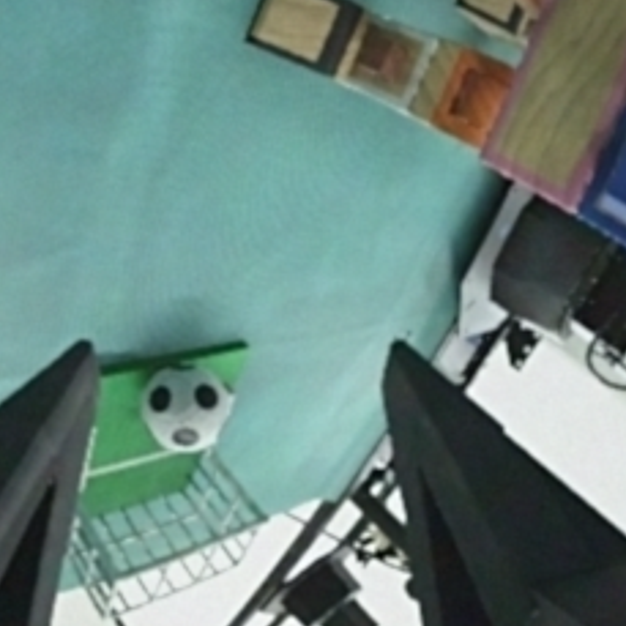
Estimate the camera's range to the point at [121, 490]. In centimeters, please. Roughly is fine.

approx. 33 cm

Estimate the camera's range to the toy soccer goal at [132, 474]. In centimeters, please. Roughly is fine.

approx. 33 cm

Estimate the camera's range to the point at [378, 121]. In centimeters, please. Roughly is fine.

approx. 29 cm

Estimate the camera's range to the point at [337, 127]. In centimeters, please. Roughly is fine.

approx. 27 cm

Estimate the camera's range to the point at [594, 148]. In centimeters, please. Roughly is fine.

approx. 13 cm

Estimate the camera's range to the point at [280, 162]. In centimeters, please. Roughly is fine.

approx. 26 cm

